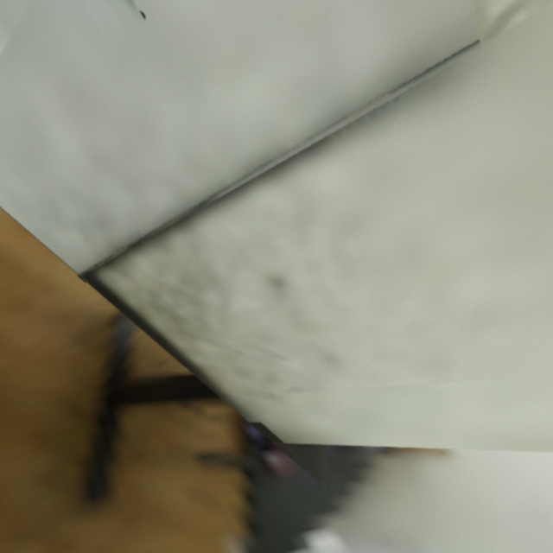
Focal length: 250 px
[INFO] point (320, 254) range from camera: 40 inches
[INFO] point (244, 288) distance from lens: 49 inches
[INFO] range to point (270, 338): 57 inches
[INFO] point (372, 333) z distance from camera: 49 inches
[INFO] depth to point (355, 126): 29 inches
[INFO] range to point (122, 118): 34 inches
